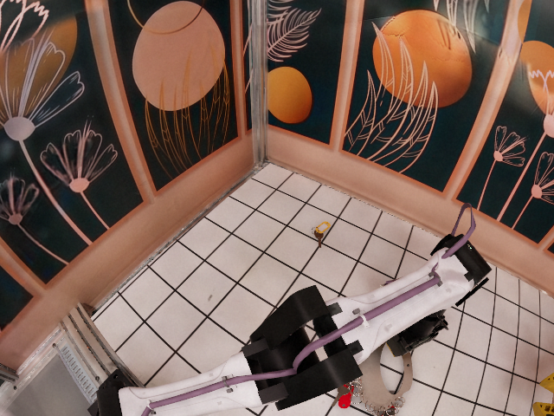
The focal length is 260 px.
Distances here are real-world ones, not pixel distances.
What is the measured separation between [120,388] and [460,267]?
0.451m

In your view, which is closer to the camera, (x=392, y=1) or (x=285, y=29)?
(x=392, y=1)

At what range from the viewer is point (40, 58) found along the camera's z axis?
9.22 inches

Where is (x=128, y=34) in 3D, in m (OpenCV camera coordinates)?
(-0.273, -0.319, 0.347)

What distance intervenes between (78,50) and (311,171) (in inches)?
28.38

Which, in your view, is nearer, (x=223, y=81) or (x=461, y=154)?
(x=461, y=154)

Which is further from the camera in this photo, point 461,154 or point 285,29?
point 285,29

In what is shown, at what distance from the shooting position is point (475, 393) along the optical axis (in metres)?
0.329

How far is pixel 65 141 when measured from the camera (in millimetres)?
342

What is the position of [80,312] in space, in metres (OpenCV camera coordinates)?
(-0.470, 0.250, 0.463)

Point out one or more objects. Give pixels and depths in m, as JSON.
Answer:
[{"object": "metal key plate", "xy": [375, 381], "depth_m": 0.374}]

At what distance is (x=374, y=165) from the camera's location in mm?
684

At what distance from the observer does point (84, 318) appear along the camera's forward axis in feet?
1.490

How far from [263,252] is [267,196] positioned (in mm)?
194

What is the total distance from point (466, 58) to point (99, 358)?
3.265 ft

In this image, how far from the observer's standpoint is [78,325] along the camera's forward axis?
16.99 inches

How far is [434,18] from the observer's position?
362 mm

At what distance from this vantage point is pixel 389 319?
0.661ft
